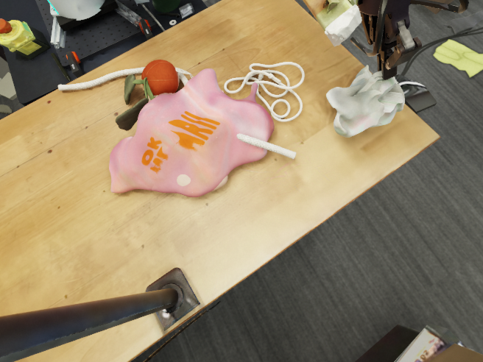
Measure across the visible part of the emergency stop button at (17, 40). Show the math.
Actual size ≈ 9.7 cm
Opposite edges: (11, 51), (27, 24)
Size in pixels = √((27 - 11)² + (51 - 24)²) = 31 px
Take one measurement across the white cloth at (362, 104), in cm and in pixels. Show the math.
Actual size ≈ 12.2 cm
Opposite edges: (333, 124), (396, 81)
Size in pixels = √((396 - 333)² + (124 - 81)²) = 76 px
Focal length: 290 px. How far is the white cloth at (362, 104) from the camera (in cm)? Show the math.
Distance = focal length · actual size / size in pixels = 290 · 12.2 / 76 = 46.6 cm
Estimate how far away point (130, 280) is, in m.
0.508
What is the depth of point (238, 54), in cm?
67.6
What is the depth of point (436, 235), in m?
1.310
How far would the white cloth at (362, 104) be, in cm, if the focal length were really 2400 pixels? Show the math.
Distance = focal length · actual size / size in pixels = 2400 · 12.2 / 76 = 385.3 cm
